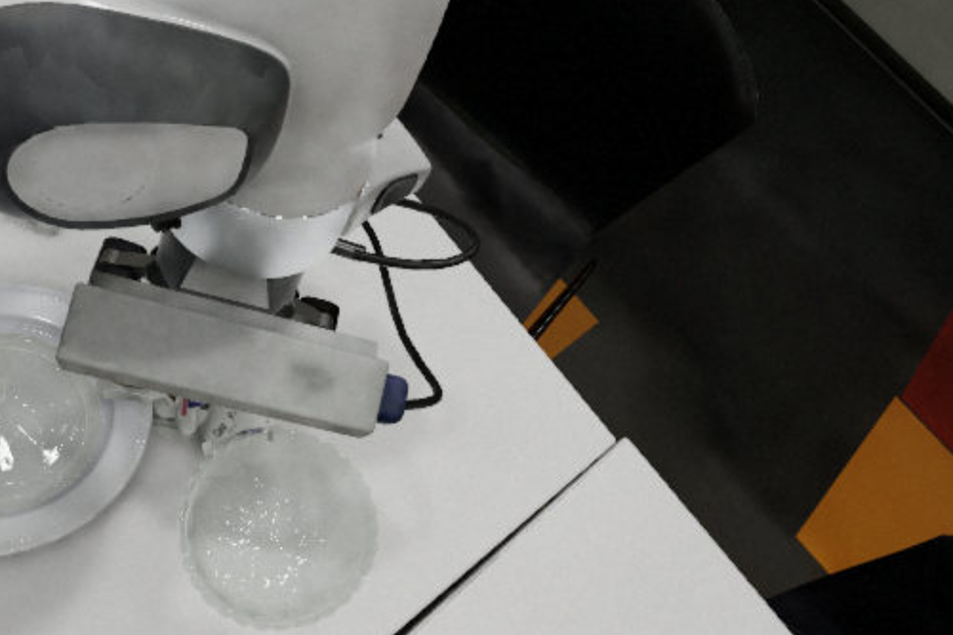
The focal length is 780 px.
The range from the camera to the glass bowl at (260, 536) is 51.9 cm.
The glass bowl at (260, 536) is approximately 12.5 cm in width.
